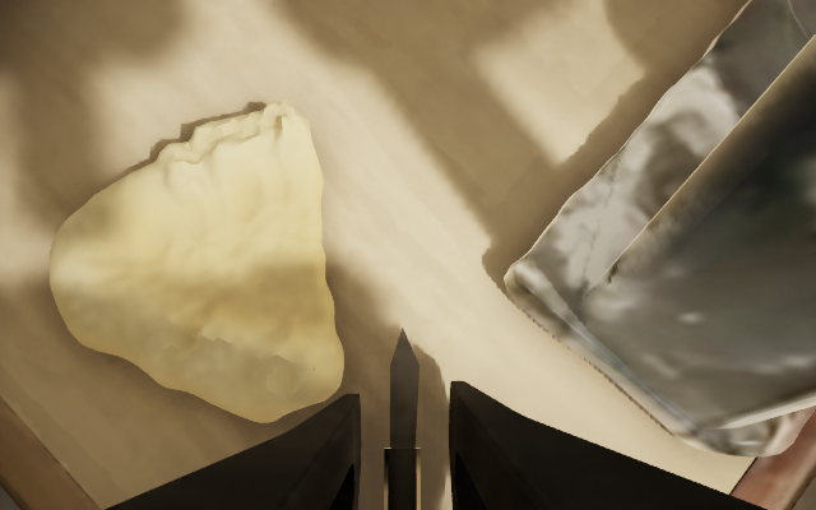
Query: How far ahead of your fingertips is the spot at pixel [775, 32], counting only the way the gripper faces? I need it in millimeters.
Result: 40
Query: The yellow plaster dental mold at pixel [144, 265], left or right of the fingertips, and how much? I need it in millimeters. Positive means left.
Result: +54
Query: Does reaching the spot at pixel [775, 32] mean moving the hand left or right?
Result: right
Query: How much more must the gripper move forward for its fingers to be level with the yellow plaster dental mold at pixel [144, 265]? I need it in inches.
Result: 0.6
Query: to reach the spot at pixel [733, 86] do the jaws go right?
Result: Yep.
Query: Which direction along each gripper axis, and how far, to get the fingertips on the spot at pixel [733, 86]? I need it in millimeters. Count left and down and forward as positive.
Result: (-71, -61, +32)
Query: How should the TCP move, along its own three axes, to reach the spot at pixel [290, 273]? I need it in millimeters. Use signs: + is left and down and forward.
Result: (+24, -25, +16)
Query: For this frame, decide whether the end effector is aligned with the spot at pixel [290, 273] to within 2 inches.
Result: Yep.
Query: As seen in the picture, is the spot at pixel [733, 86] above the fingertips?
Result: Yep.
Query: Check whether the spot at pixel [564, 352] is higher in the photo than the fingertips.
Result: Yep.
